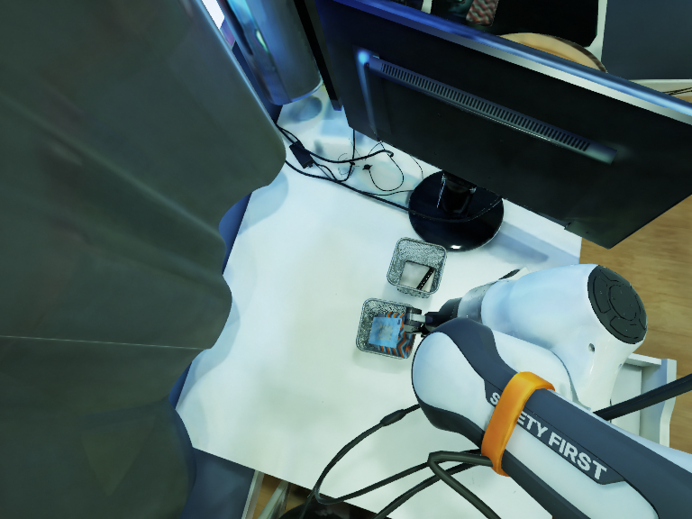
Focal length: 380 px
### how far is it the light blue rectangle at x=390, y=327 to the gray pen holder at x=405, y=279
Round it.
approximately 14 cm

### How far away from the viewer does the light blue rectangle at x=390, y=327 sit? Round it.
approximately 72 cm

### Depth-wise, the black monitor at x=613, y=128 or the gray pen holder at x=405, y=279: which comes first?
the black monitor

### I'd like the distance from the camera to the surface at x=328, y=447. Round it.
approximately 75 cm

